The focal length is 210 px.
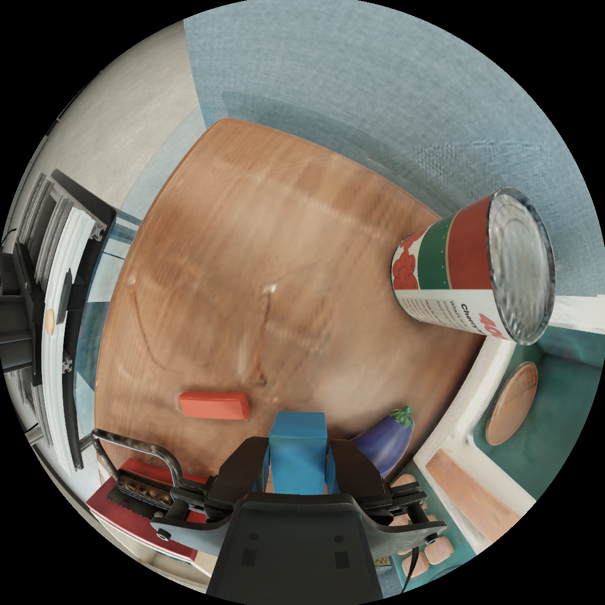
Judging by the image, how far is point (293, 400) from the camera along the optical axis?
0.424 ft

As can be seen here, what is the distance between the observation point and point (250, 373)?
12.8 centimetres

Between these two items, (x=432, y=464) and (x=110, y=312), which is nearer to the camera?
(x=432, y=464)

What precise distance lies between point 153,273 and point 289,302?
0.101 meters

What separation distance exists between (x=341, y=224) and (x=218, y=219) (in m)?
0.081

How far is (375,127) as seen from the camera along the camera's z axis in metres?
0.118

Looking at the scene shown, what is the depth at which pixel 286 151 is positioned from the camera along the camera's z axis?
0.125 m

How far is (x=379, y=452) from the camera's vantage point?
0.334ft

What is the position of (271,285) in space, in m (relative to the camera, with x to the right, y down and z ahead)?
(-0.019, -0.010, 0.127)

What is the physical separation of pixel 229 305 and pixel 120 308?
10.0 cm

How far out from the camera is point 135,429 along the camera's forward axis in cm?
12.8

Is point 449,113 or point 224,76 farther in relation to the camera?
point 224,76

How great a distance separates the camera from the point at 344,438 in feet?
0.429

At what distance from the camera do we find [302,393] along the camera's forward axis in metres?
0.129

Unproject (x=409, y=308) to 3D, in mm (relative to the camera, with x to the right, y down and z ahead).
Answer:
(65, 3, 118)

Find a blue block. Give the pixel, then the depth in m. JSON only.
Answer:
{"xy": [301, 471], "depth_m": 0.085}

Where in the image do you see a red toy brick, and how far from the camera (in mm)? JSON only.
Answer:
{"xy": [234, 409], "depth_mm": 117}

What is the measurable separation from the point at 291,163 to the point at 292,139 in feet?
0.078
